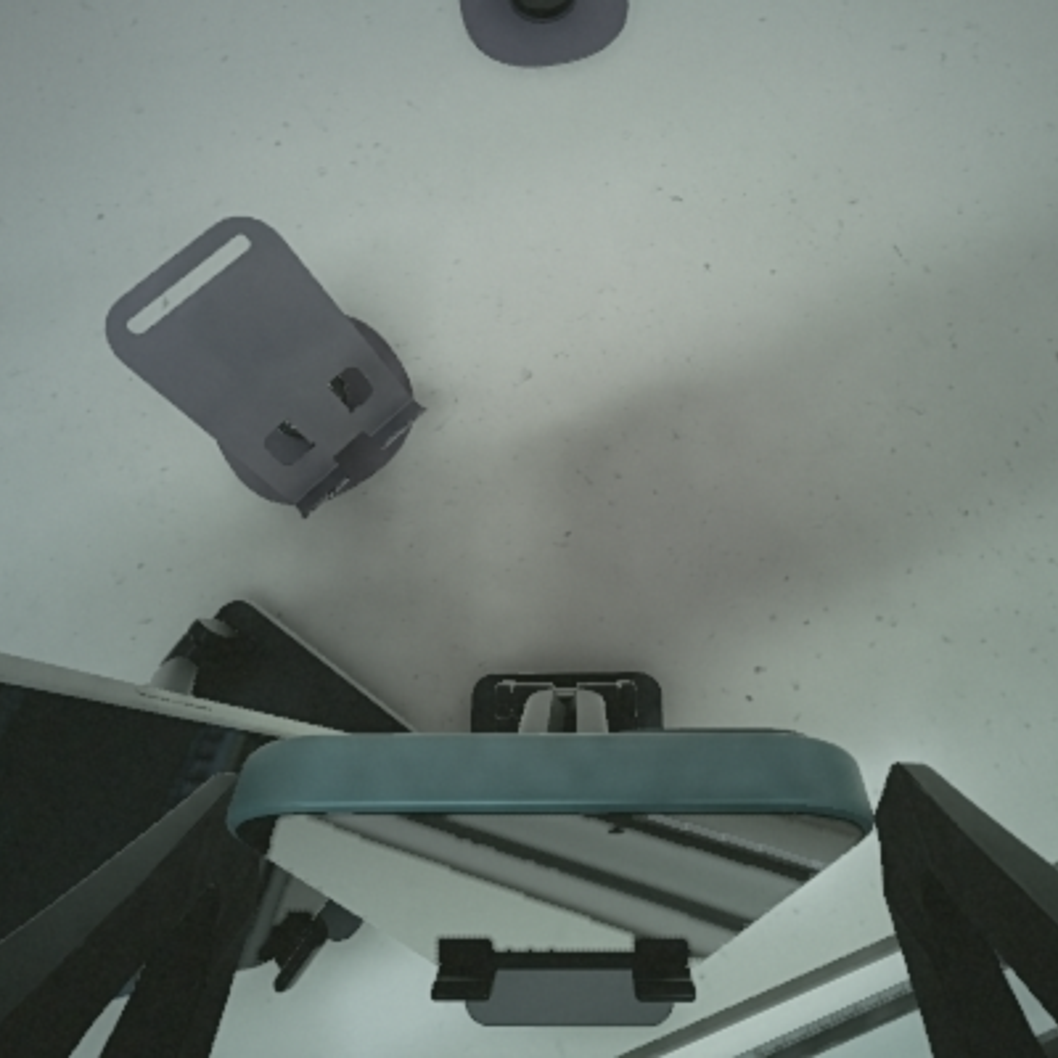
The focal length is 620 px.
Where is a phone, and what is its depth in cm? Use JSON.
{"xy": [535, 815], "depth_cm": 6.1}
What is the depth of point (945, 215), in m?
0.28
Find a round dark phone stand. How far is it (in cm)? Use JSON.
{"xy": [302, 400], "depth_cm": 20.9}
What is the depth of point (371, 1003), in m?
0.21
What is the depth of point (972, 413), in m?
0.26
